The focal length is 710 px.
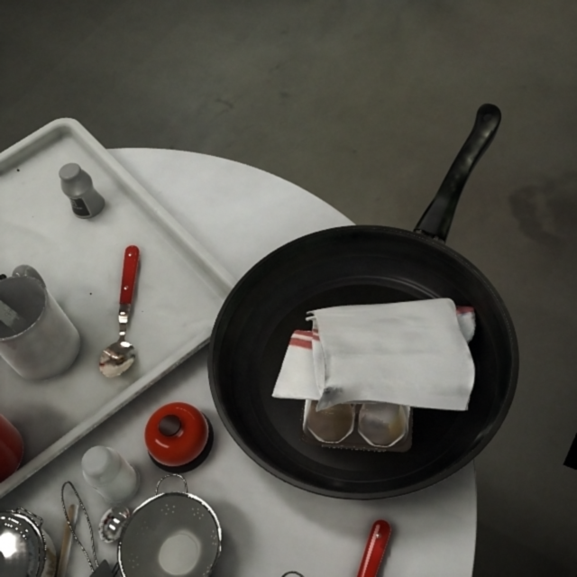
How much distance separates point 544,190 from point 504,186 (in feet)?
0.317

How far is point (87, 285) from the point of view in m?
0.864

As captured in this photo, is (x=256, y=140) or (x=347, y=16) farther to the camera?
(x=347, y=16)

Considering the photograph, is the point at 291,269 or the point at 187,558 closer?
the point at 187,558

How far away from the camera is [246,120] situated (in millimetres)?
2051

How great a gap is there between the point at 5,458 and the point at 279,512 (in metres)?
0.281

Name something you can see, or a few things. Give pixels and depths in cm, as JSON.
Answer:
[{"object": "spoon", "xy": [121, 361], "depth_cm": 79.1}, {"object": "small white shaker", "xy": [115, 482], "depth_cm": 67.8}, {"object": "round metal strainer", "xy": [160, 527], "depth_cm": 68.2}, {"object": "white cloth", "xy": [343, 342], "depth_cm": 67.5}, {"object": "red dome", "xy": [177, 433], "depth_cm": 70.6}]

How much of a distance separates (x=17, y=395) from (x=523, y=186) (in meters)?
1.399

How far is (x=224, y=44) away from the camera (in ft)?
7.403

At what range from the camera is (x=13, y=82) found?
89.81 inches

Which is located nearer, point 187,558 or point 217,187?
point 187,558

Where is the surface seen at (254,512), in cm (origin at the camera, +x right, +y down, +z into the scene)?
(-3.3, 21.9, 69.1)

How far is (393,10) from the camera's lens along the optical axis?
7.372 ft

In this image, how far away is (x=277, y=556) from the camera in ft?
2.185

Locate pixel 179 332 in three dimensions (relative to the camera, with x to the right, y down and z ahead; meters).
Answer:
(-0.124, 0.050, 0.810)

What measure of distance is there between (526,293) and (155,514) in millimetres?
1177

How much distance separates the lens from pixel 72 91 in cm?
222.0

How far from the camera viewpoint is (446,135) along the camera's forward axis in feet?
6.304
